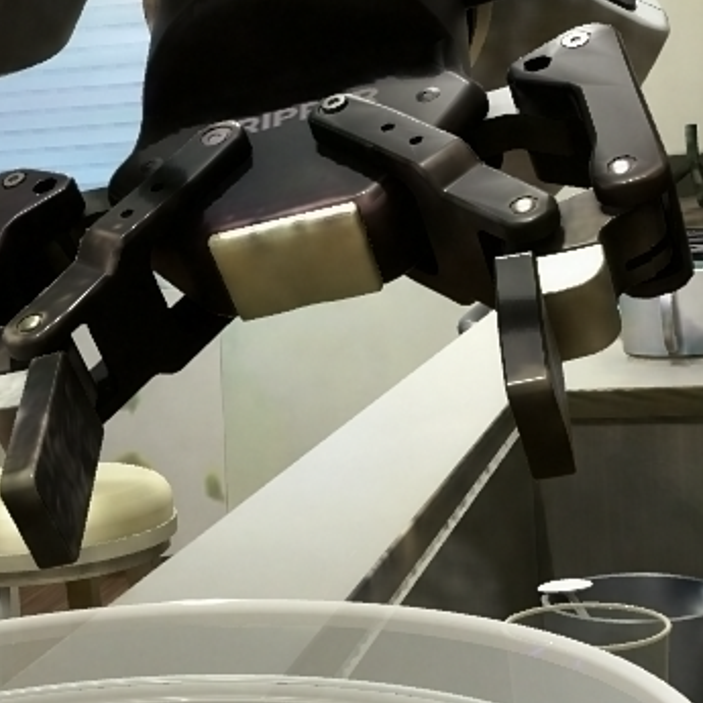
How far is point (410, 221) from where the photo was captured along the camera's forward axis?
0.35 metres

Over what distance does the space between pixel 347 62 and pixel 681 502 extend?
35.30 inches

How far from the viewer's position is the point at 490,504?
1039 mm

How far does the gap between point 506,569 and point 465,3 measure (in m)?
0.72

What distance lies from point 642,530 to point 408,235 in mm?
920

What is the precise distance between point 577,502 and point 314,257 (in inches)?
36.25

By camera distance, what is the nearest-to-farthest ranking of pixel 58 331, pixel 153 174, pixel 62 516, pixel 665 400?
pixel 62 516, pixel 58 331, pixel 153 174, pixel 665 400

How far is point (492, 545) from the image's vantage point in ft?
3.41

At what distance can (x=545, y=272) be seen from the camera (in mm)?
313

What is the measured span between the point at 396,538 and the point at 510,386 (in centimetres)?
51.9

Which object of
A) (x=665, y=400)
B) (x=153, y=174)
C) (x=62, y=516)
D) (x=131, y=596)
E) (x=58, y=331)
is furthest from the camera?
(x=665, y=400)

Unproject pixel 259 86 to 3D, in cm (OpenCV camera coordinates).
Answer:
(-2.0, -5.8, 38.2)

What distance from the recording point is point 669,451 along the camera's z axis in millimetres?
1228

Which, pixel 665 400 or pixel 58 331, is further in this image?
pixel 665 400

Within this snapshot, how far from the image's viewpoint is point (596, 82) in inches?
13.53

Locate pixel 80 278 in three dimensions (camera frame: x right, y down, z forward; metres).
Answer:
(-0.053, -0.014, 0.344)

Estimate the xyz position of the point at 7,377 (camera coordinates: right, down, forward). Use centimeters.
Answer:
(-6.6, 0.5, 33.5)

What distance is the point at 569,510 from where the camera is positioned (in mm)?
1248

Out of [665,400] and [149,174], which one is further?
[665,400]

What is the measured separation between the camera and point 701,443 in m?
1.22

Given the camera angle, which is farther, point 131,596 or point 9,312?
point 131,596

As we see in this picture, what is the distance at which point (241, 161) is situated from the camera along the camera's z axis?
36.2cm

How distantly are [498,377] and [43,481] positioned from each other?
1016mm
